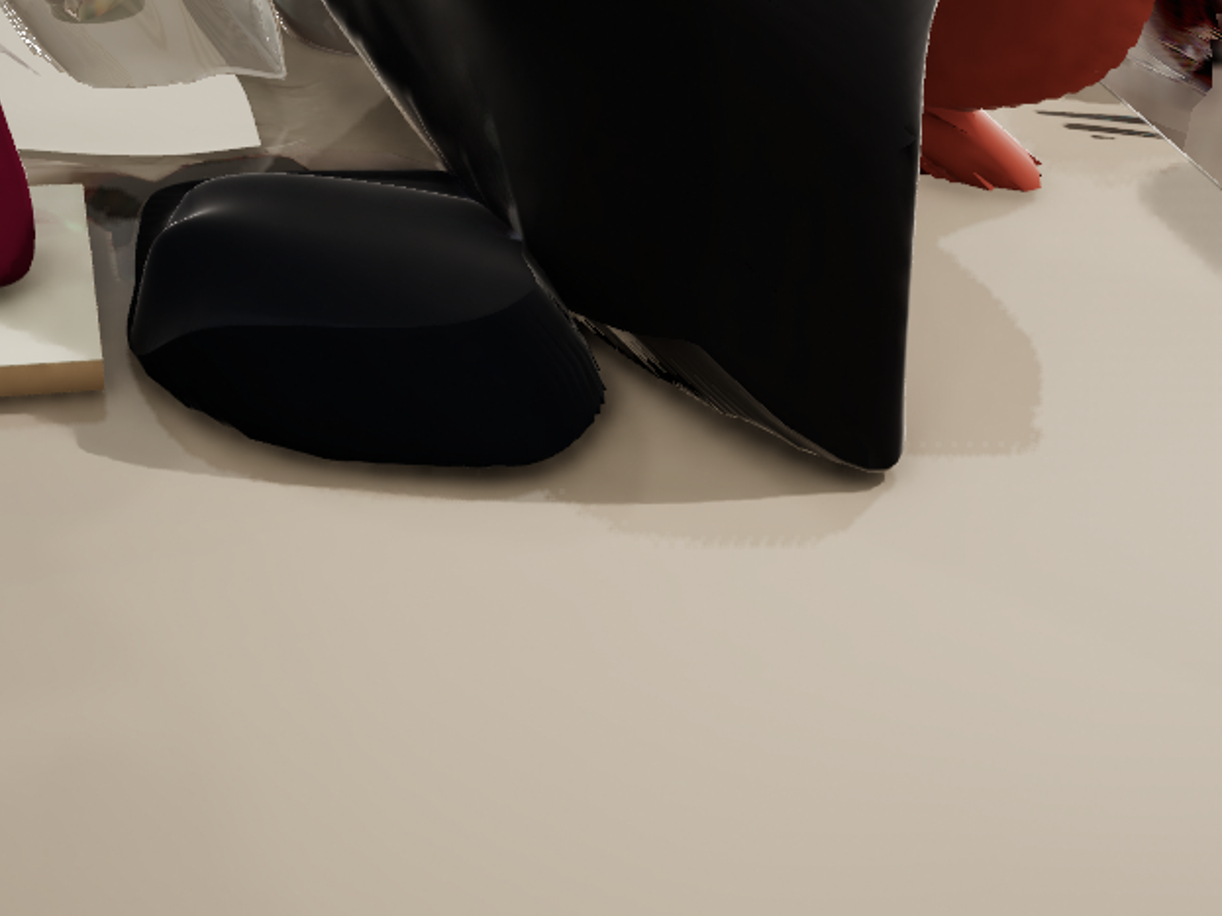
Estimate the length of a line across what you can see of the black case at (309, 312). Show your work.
Actual size ≈ 19.8 cm
Opposite edges: (129, 306), (574, 323)
Size in the image = √((574 - 129)² + (323 - 306)²) = 445 px
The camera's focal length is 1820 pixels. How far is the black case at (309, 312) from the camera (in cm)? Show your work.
Depth = focal length × actual size / size in the image = 1820 × 19.8 / 445 = 81.0 cm
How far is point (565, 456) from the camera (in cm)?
76.9
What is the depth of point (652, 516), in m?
0.739
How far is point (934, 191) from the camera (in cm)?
98.4
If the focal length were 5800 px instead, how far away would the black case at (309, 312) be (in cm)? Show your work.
Depth = focal length × actual size / size in the image = 5800 × 19.8 / 445 = 258.1 cm
